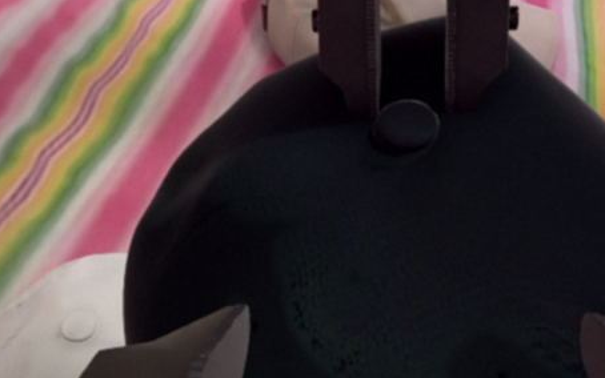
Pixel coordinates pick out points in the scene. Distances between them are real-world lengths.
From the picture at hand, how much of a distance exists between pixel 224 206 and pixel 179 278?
0.02 metres

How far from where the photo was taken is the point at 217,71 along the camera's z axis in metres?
0.71

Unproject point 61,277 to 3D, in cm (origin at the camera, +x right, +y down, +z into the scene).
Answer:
(-11.3, 4.2, 39.6)

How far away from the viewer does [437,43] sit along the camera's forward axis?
8.56 inches

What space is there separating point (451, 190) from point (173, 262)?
6.7 centimetres

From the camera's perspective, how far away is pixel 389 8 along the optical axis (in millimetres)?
665

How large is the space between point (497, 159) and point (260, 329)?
6.6 cm

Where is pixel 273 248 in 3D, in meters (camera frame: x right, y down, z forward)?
(-0.006, 0.013, 0.187)

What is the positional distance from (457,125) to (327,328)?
0.189 feet

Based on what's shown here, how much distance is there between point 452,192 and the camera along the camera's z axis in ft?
0.60

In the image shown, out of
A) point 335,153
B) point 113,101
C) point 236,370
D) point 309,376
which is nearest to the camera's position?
point 236,370

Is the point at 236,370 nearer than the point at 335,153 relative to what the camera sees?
Yes

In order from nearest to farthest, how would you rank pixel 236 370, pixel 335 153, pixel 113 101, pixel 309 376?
1. pixel 236 370
2. pixel 309 376
3. pixel 335 153
4. pixel 113 101

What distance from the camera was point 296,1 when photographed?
67.5cm

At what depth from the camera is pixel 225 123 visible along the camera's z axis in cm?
23.4

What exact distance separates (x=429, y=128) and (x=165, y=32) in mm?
590

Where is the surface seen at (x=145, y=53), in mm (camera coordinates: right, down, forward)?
(-133, -115, 724)

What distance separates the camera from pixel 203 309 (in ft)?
0.62

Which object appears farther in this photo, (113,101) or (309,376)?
(113,101)

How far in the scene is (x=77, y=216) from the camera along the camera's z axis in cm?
58.1

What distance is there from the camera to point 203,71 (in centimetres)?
70.6

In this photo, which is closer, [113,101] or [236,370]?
[236,370]

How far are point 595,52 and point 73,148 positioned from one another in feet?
1.55
